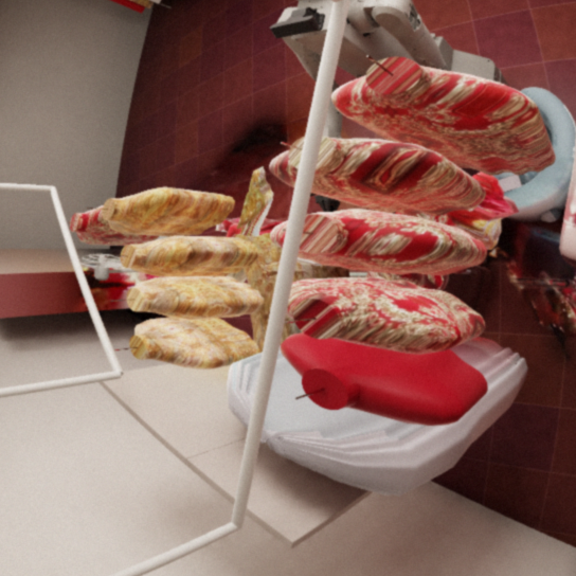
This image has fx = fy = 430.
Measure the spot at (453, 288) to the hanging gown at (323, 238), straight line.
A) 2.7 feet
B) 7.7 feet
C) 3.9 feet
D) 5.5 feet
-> D)
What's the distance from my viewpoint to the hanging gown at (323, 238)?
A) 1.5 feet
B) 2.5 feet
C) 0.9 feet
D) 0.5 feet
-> B)
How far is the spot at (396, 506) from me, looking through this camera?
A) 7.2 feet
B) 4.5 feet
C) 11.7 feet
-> A)
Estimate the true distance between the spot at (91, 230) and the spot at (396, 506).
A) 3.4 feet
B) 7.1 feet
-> B)
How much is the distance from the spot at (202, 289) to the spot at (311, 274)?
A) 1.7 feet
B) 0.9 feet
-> A)
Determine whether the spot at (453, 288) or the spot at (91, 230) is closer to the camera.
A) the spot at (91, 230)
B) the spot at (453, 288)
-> A)
